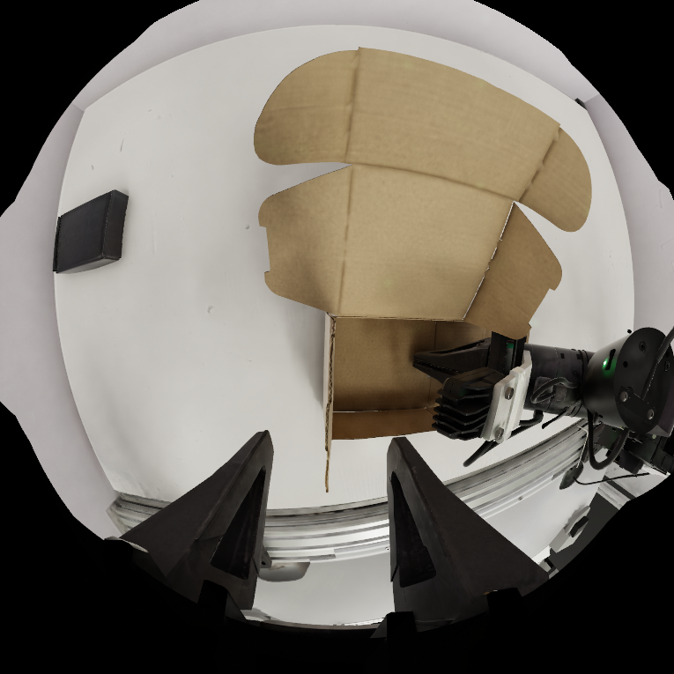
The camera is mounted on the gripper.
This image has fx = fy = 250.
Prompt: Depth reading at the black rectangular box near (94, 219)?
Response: 16.9 cm

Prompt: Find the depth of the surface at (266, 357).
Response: 23.6 cm

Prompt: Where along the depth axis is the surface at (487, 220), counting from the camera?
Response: 12.0 cm

